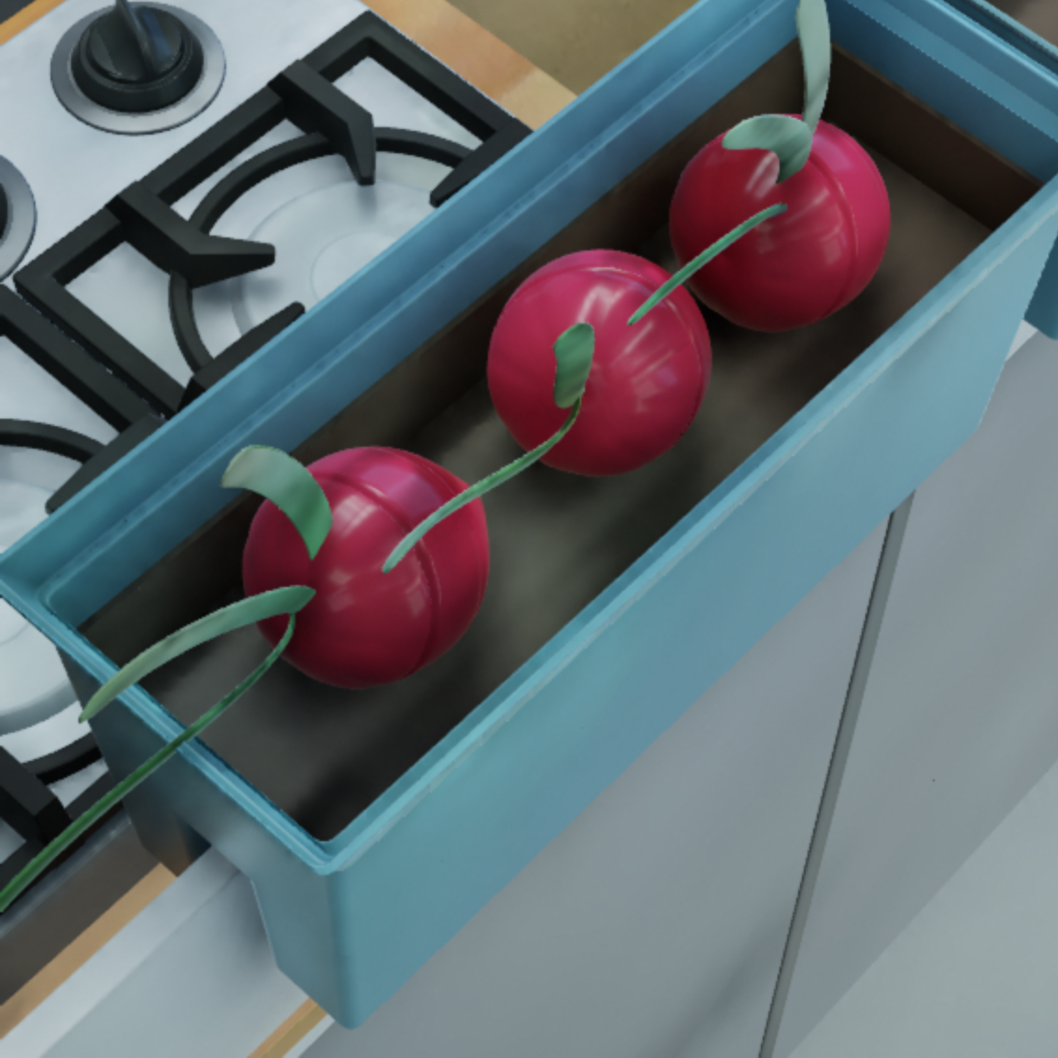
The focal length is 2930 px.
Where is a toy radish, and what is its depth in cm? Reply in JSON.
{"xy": [367, 627], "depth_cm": 59.8}
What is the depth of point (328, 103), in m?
0.838
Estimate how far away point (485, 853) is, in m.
0.651
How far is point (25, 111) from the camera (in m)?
0.850
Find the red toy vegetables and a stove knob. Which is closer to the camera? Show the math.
Red toy vegetables: pixel (791, 217), depth ≈ 66.0 cm
Stove knob: pixel (131, 75), depth ≈ 84.5 cm
Compare the depths: 66.0 < 84.5
Answer: red toy vegetables
